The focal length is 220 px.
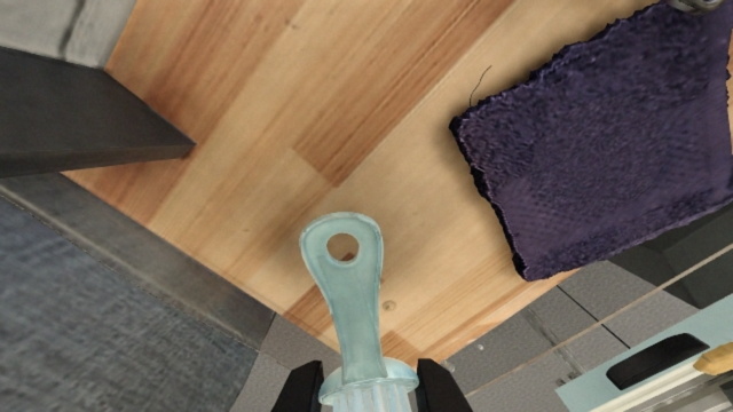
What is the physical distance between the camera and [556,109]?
0.303 ft

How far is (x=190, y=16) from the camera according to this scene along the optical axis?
0.089 m

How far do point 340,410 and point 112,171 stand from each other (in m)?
0.154

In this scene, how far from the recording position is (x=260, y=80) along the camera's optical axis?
97mm

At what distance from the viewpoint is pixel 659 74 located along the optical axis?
0.087 metres

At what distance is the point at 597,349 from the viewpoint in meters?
0.987

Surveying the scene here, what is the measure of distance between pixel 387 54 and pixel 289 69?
0.143ft

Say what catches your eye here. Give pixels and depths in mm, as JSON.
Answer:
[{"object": "pale teal brush", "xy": [379, 390], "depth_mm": 80}, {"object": "purple cloth", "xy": [645, 149], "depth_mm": 98}]

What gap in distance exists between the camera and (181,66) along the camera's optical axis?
95 mm

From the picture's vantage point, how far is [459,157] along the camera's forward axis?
0.356 ft

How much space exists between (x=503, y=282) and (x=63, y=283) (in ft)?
0.741

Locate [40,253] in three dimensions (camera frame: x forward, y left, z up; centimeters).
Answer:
(10.0, 15.1, -2.2)

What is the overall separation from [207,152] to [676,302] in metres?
1.634

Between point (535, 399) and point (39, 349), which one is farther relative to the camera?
point (535, 399)

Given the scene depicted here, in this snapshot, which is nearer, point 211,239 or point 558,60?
point 558,60

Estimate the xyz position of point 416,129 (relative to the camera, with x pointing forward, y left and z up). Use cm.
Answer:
(10.4, -2.4, 3.7)

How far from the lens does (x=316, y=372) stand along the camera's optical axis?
8.6cm
